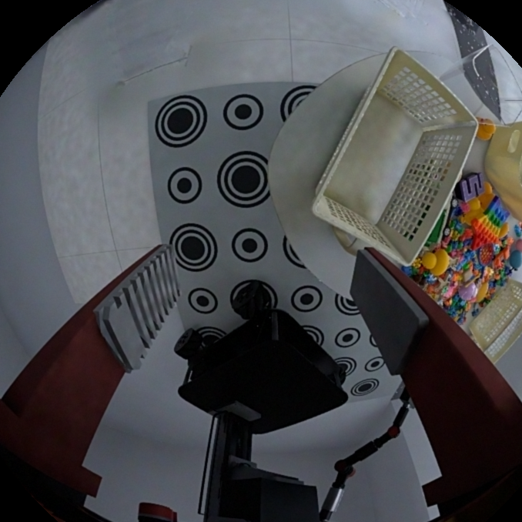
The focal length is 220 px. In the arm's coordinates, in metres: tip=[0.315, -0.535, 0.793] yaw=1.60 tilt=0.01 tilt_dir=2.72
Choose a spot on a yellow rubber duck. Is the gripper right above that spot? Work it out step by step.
Yellow rubber duck: pixel (433, 262)
Going straight down, the gripper lands at: (270, 178)
Gap right in the picture ~ 0.295 m
Gap up in the picture ~ -0.093 m
Picture right, in the arm's axes = (cos(yaw), sin(yaw)) = (cos(1.60), sin(1.60)) = (-0.029, 1.000)
Picture up, in the arm's axes = (-sin(yaw), cos(yaw)) = (-1.000, -0.029)
Move = gap right * picture right + gap up * picture up = 0.295 * (-0.029, 1.000) + (-0.093) * (-1.000, -0.029) = (0.084, 0.298) m
Goal = tip + move = (0.315, -0.535) + (0.084, 0.298) = (0.399, -0.237) m
Length of the move = sqrt(0.084**2 + 0.298**2) = 0.310 m
Lined up (within 0.02 m)? 0.310 >= 0.02, so no
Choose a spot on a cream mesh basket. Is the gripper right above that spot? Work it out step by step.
Cream mesh basket: pixel (383, 124)
Going straight down, the gripper lands at: (270, 178)
Gap right in the picture ~ 0.171 m
Gap up in the picture ~ 0.124 m
Picture right, in the arm's axes = (cos(yaw), sin(yaw)) = (cos(1.60), sin(1.60)) = (-0.029, 1.000)
Picture up, in the arm's axes = (-sin(yaw), cos(yaw)) = (-1.000, -0.029)
Move = gap right * picture right + gap up * picture up = 0.171 * (-0.029, 1.000) + 0.124 * (-1.000, -0.029) = (-0.129, 0.167) m
Goal = tip + move = (0.315, -0.535) + (-0.129, 0.167) = (0.186, -0.368) m
Length of the move = sqrt((-0.129)**2 + 0.167**2) = 0.211 m
Lined up (within 0.02 m)? 0.211 >= 0.02, so no
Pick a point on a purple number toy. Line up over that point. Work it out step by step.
Purple number toy: pixel (473, 180)
Going straight down, the gripper lands at: (270, 178)
Gap right in the picture ~ 0.361 m
Gap up in the picture ~ 0.072 m
Picture right, in the arm's axes = (cos(yaw), sin(yaw)) = (cos(1.60), sin(1.60)) = (-0.029, 1.000)
Picture up, in the arm's axes = (-sin(yaw), cos(yaw)) = (-1.000, -0.029)
Move = gap right * picture right + gap up * picture up = 0.361 * (-0.029, 1.000) + 0.072 * (-1.000, -0.029) = (-0.082, 0.359) m
Goal = tip + move = (0.315, -0.535) + (-0.082, 0.359) = (0.233, -0.176) m
Length of the move = sqrt((-0.082)**2 + 0.359**2) = 0.368 m
Lined up before moving (within 0.02 m)? 0.368 >= 0.02, so no
